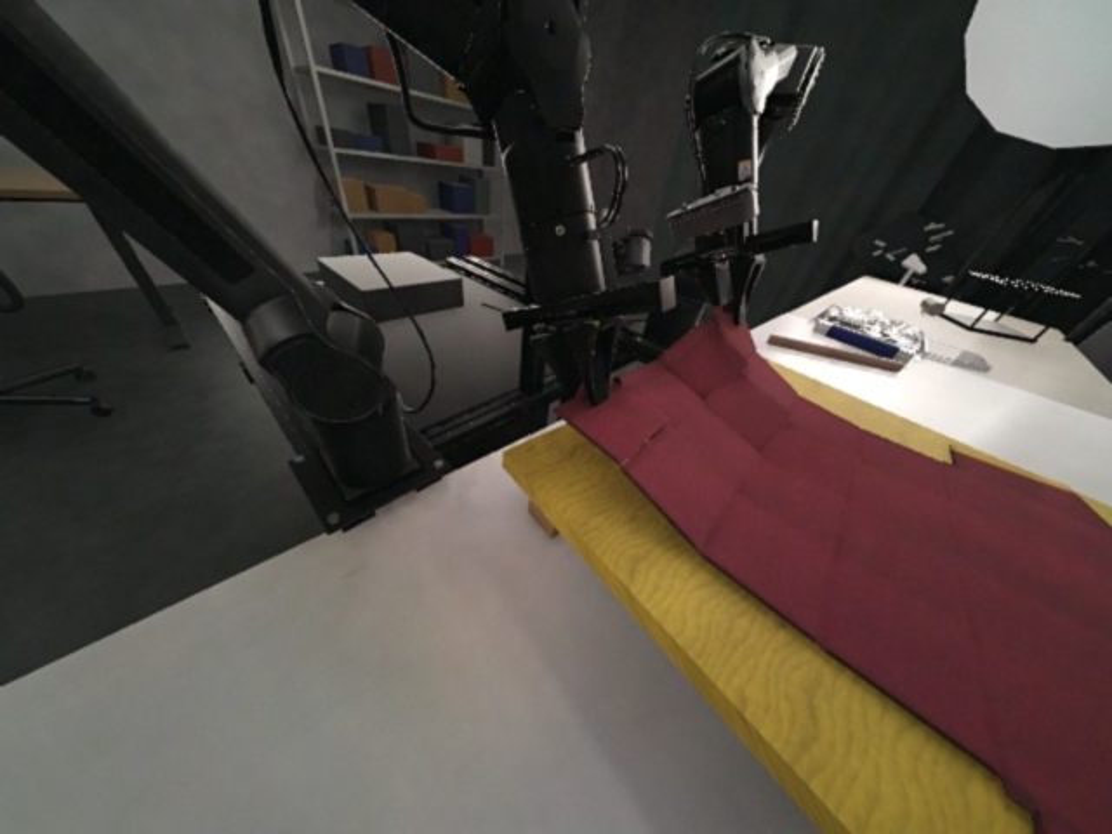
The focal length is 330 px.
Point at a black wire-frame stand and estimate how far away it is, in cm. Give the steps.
Pixel: (980, 324)
Opposite edges: (1005, 338), (1017, 280)
Size in pixels = √((1017 − 1005)² + (338 − 280)²) = 59 px
Real size ≈ 20.2 cm
Distance from the camera = focal length × real size / size in pixels = 330 × 20.2 / 59 = 113.0 cm
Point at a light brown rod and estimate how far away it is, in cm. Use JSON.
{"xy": [781, 343], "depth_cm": 79.8}
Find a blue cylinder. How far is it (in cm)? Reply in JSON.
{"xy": [895, 353], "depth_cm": 81.0}
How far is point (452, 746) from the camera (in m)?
0.202
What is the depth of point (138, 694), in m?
0.204
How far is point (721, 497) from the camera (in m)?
0.266
